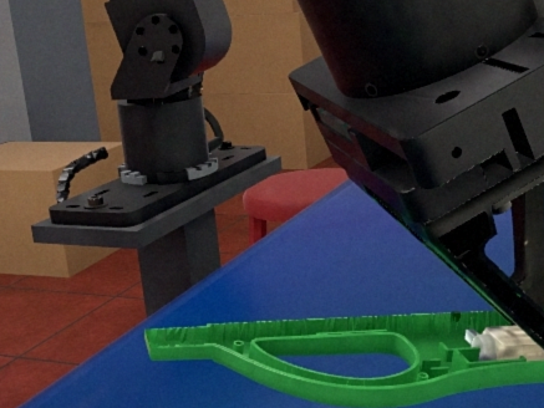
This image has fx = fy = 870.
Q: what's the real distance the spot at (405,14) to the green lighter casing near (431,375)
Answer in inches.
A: 4.1 in.
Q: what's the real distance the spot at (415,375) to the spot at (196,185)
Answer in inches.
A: 16.4 in.
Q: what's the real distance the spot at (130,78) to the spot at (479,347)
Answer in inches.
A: 16.3 in.
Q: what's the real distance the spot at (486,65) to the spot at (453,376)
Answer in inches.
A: 3.4 in.
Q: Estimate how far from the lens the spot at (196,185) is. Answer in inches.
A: 25.1 in.
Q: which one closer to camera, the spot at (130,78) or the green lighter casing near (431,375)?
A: The green lighter casing near (431,375).
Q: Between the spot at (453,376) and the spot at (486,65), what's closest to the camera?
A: The spot at (486,65).
